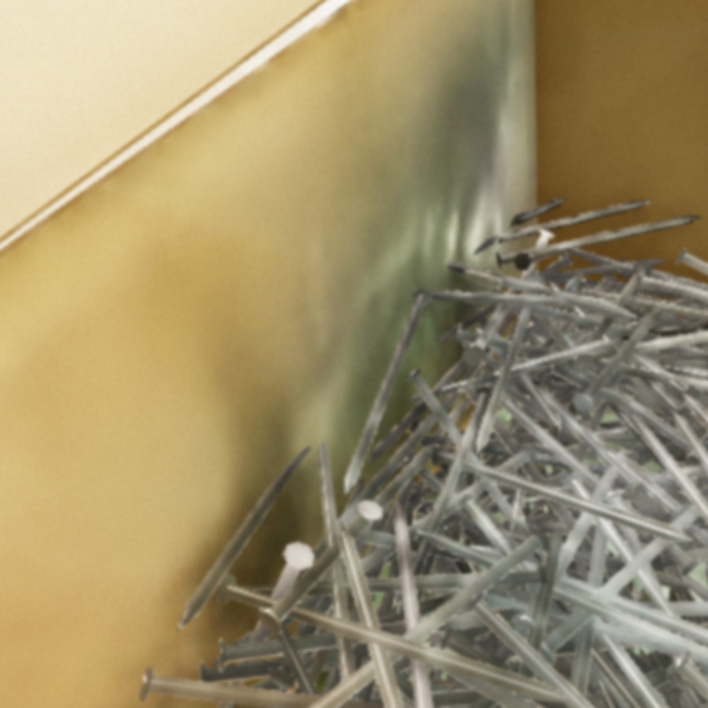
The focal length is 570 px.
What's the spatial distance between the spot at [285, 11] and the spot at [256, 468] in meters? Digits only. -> 0.097
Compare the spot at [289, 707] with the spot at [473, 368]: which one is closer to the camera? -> spot at [289, 707]
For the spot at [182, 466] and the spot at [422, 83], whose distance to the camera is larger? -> spot at [422, 83]
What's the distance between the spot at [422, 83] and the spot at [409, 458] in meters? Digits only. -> 0.107
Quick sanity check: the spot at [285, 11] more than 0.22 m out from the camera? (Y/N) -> N
